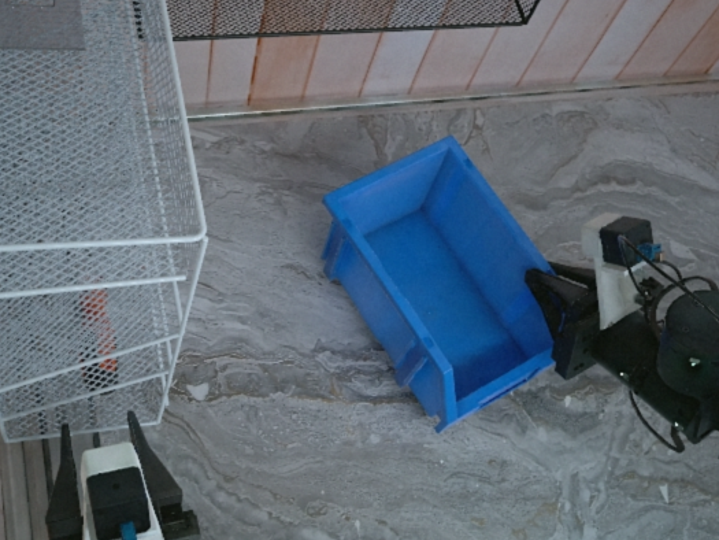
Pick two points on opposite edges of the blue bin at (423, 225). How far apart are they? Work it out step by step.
Actual span ~ 24.8 cm
Edges: (373, 171), (516, 389)
Span in the image = sqrt((516 - 373)**2 + (389 - 171)**2) = 261 px
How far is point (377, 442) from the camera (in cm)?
81.9
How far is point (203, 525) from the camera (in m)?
0.76
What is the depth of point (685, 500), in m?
0.85
